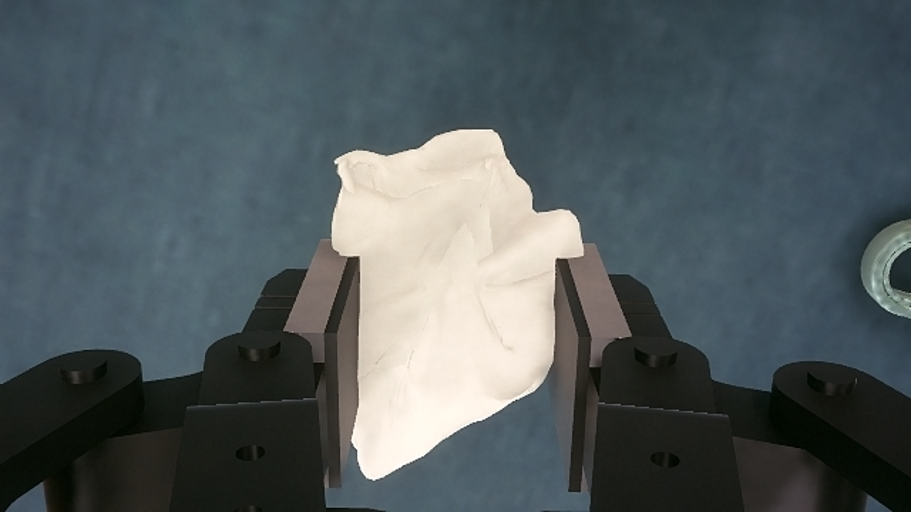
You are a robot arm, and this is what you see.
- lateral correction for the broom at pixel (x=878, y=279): right
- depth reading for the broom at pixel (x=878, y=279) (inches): 8.4
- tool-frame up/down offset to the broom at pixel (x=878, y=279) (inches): 0.6 down
